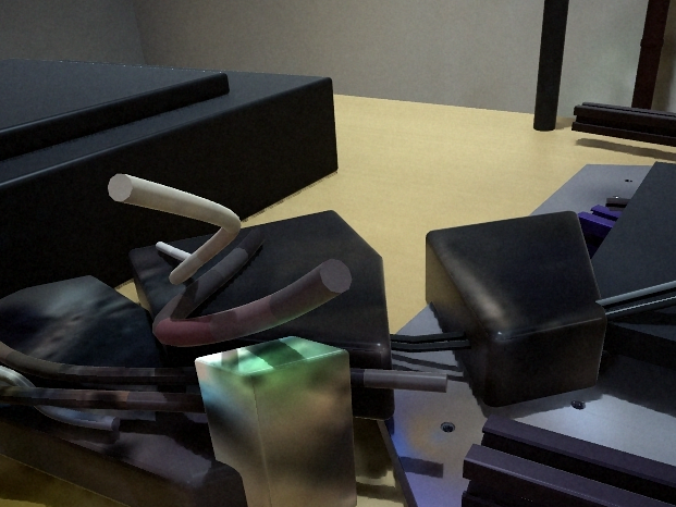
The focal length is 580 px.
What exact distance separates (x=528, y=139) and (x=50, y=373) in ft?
1.72

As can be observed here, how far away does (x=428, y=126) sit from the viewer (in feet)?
2.26

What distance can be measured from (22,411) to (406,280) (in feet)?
0.73

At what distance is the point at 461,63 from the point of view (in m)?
1.75

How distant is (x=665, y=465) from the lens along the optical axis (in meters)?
0.18

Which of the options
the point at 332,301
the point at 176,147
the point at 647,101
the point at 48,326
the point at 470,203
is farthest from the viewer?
the point at 647,101

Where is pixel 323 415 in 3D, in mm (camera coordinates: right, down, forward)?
(-5, 53, 192)

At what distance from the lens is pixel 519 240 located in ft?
0.99

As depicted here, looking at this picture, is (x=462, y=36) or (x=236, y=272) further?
(x=462, y=36)

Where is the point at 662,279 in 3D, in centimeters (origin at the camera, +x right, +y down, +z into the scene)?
(15.0, 1.2, 26.8)

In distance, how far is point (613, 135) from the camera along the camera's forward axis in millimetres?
563

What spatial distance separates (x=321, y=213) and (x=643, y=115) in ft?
1.15

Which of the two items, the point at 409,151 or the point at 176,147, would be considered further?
the point at 409,151

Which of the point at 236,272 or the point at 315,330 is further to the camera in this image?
the point at 236,272

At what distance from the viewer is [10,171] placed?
32.8cm

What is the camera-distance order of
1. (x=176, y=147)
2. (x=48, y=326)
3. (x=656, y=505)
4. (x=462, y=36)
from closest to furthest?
(x=656, y=505) < (x=48, y=326) < (x=176, y=147) < (x=462, y=36)

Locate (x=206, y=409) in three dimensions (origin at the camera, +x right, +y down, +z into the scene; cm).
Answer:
(-4.4, 5.2, 19.3)

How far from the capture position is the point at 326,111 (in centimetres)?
52.8

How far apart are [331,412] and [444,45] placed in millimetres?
1739

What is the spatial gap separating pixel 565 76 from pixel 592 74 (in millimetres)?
71

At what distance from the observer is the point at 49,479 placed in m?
0.24

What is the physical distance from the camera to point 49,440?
8.84 inches

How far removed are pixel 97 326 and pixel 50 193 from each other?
0.313 feet
